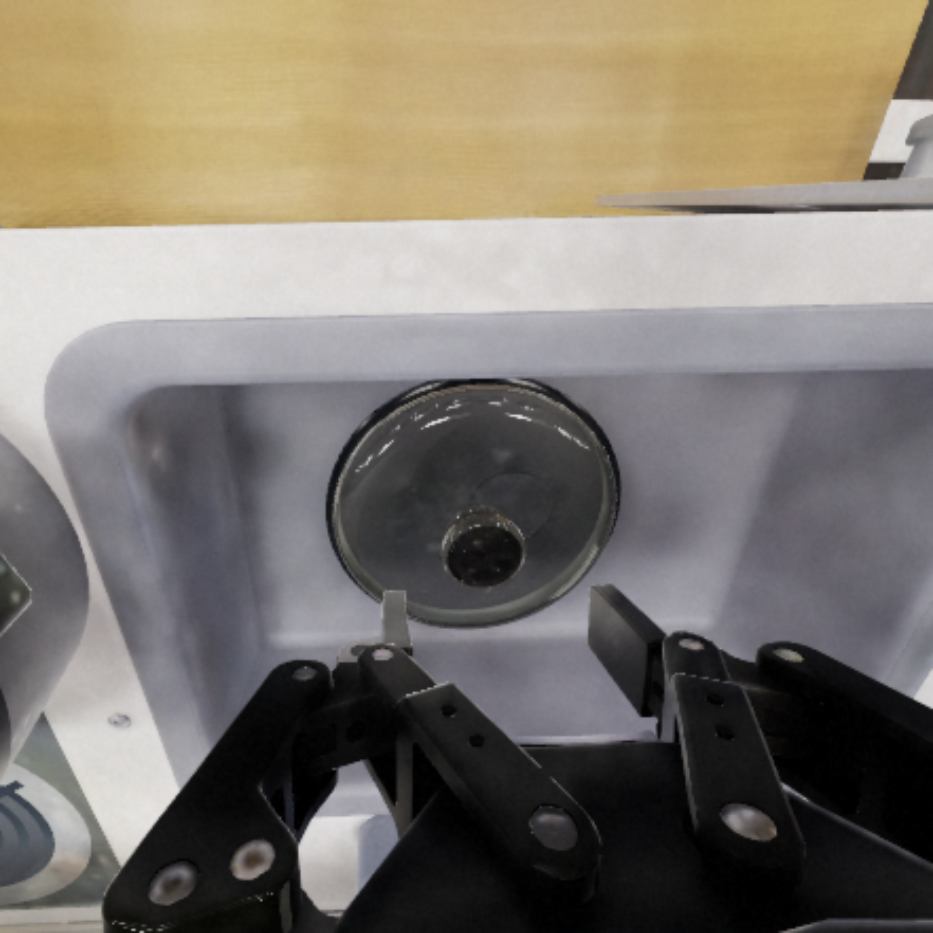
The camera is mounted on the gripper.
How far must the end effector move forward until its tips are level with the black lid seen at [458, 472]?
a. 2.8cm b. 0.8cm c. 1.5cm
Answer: a
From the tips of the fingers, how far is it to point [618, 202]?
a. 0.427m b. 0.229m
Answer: a
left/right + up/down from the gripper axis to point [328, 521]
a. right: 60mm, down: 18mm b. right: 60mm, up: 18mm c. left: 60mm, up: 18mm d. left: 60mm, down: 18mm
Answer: c
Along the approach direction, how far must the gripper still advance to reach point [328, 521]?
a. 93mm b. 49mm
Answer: b
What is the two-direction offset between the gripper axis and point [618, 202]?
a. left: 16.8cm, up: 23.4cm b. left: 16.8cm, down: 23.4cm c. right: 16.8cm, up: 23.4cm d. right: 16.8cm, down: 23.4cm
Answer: c
